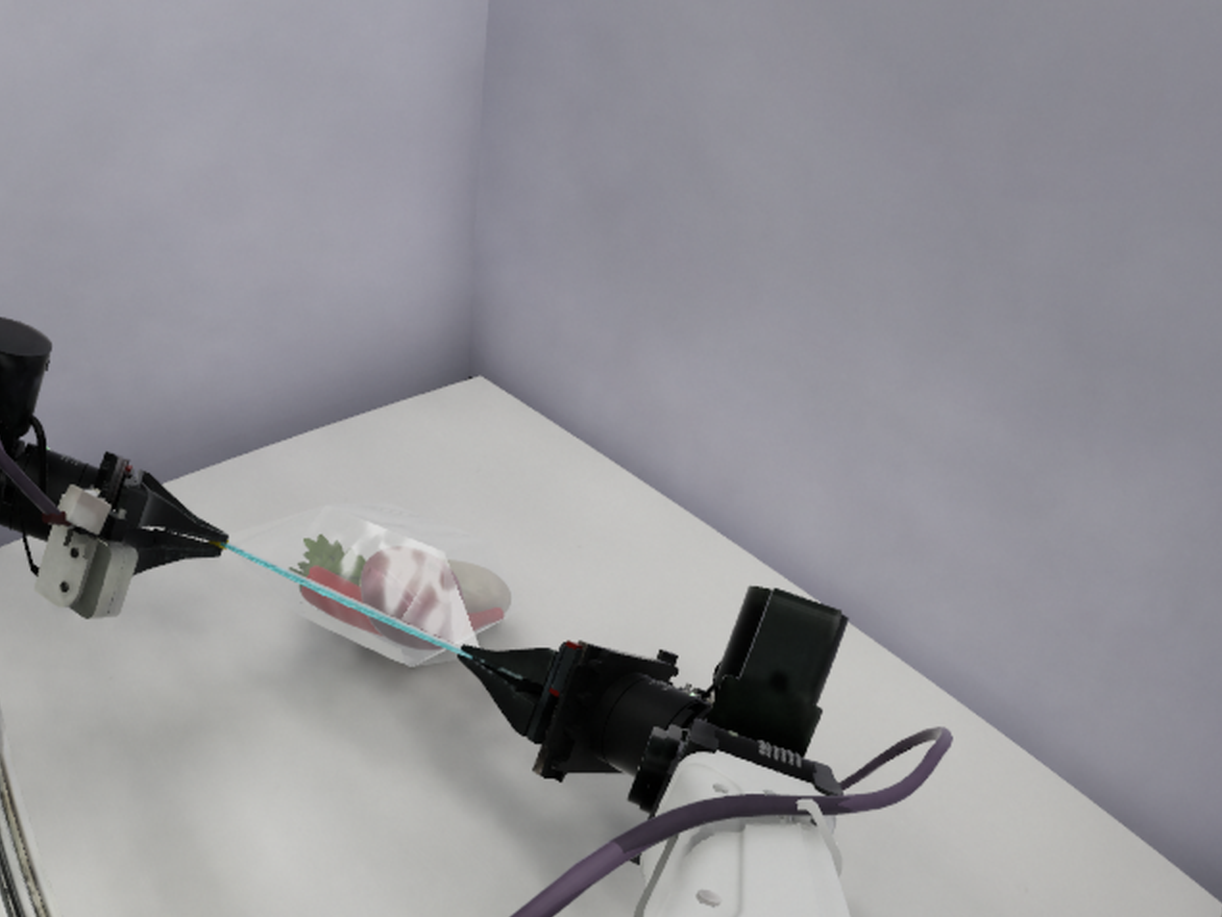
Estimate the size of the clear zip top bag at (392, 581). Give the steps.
Actual span ≈ 20.3 cm
Edges: (250, 528), (499, 622)
Apparent span = √((499 - 250)² + (622 - 528)²) = 266 px
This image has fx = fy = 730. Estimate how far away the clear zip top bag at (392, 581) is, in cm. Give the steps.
Distance = focal length × actual span / apparent span = 730 × 20.3 / 266 = 55.7 cm
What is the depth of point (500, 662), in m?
0.42
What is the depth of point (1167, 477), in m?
0.39
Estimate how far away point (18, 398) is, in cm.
34.8
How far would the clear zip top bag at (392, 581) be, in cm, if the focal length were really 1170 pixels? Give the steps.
Distance = focal length × actual span / apparent span = 1170 × 20.3 / 266 = 89.3 cm
